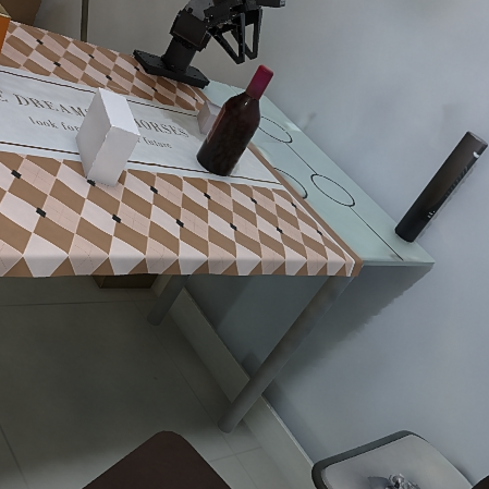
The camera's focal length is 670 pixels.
the dark bottle seen at x=233, y=118 measured width (millimeters) = 75
the dark bottle seen at x=233, y=118 major axis length (millimeters) = 154
distance the dark bottle seen at x=233, y=118 to the dark cylinder seen at x=467, y=158 (millimeters) = 540
